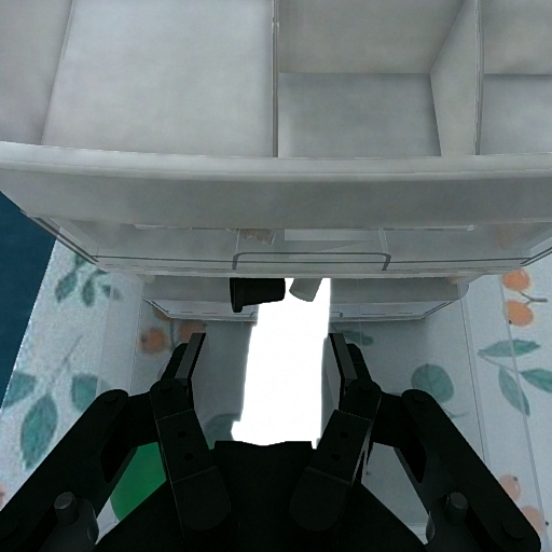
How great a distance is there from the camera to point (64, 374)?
0.963 feet

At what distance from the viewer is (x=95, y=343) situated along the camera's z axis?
30.1 cm

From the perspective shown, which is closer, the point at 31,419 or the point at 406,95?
the point at 406,95

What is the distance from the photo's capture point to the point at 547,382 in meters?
0.292

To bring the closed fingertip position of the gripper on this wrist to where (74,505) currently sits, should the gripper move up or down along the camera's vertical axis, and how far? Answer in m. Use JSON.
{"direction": "down", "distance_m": 0.025}

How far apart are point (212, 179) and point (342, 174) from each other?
36mm

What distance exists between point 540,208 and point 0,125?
17.1cm

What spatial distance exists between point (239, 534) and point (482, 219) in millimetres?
120

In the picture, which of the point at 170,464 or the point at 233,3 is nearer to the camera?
the point at 170,464

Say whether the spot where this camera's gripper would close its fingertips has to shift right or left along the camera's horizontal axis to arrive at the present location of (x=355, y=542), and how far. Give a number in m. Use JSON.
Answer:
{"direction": "right", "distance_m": 0.023}

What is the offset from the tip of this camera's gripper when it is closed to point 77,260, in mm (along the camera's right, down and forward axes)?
(-164, -50, 136)

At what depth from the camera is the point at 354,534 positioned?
94mm

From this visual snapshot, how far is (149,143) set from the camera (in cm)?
13.5

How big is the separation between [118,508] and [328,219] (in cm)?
15.3

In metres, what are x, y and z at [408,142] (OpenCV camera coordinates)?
(0.047, -0.048, 0.136)

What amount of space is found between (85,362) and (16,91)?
0.226 m

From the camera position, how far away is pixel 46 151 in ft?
0.345

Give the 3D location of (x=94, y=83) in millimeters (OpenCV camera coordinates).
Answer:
(-68, -72, 142)

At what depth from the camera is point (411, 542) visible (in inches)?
3.64

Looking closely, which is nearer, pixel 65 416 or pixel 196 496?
pixel 196 496

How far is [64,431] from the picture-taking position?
28.1 centimetres

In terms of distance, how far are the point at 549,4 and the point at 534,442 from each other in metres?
0.282

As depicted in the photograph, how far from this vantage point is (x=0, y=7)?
0.113 meters

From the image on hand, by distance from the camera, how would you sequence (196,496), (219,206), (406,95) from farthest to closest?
1. (406,95)
2. (219,206)
3. (196,496)

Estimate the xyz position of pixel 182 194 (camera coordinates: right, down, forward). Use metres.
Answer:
(-0.028, -0.024, 0.114)

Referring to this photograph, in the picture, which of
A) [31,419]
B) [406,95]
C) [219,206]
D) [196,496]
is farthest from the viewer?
[31,419]

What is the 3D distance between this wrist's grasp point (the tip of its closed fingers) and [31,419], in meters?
0.214
